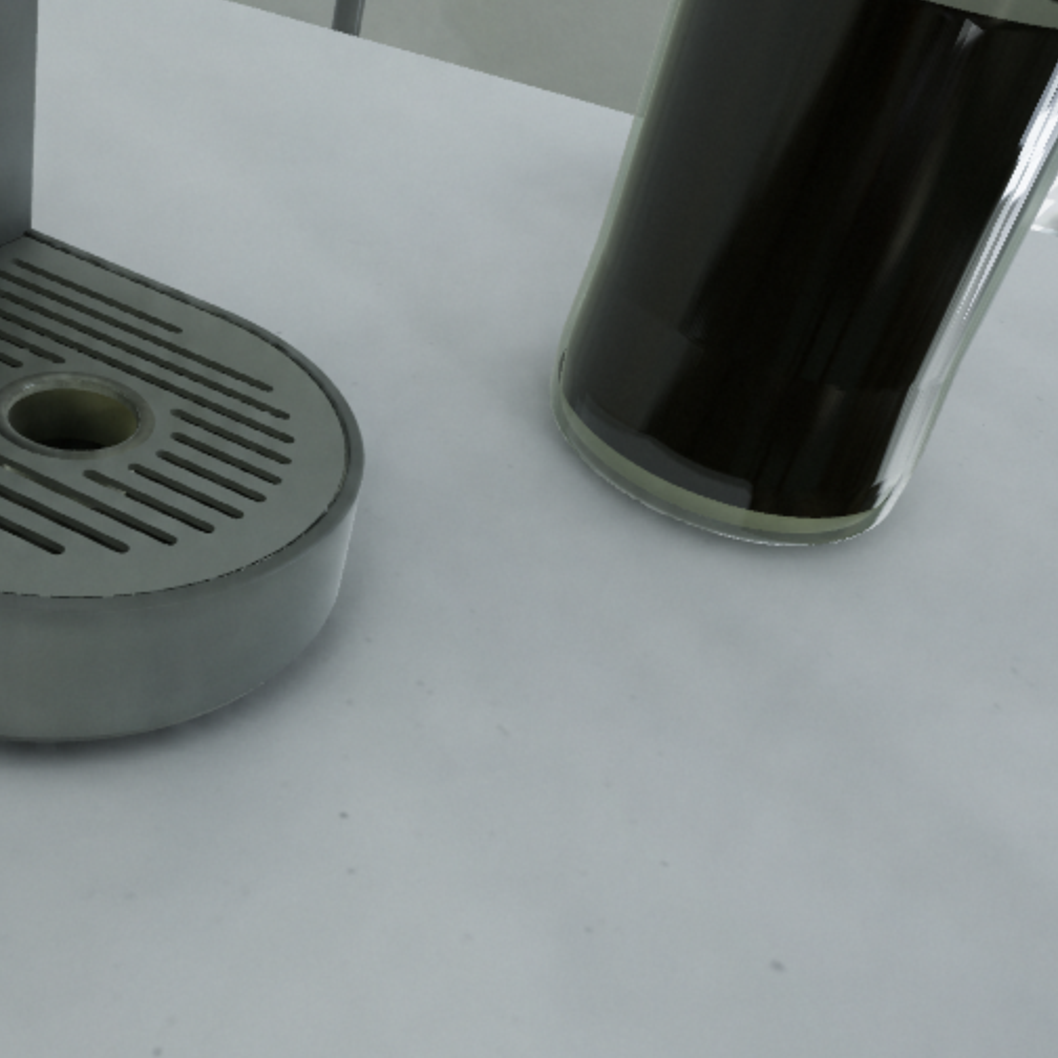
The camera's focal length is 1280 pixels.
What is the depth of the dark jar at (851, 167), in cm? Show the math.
Real size: about 8.4 cm
Endpoints: (650, 64), (1017, 253)
Size in pixels = sqrt((1017 - 650)^2 + (253 - 64)^2) = 413 px
Distance from the camera = focal length * real size / size in pixels = 1280 * 8.4 / 413 = 26.0 cm
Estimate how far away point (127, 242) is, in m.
0.350
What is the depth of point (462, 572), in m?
0.262
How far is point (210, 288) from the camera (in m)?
0.338
